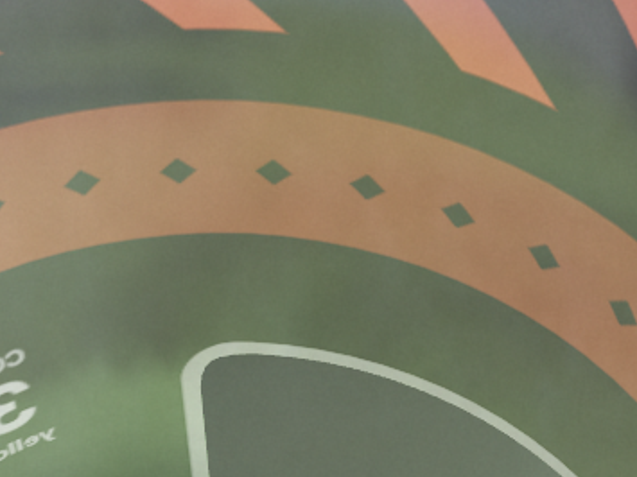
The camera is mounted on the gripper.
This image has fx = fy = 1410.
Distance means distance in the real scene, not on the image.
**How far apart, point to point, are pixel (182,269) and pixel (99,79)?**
Around 21mm.

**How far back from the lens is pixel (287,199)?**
Around 108mm.

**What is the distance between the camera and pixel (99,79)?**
Around 99mm.

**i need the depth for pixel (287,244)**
Around 112mm.

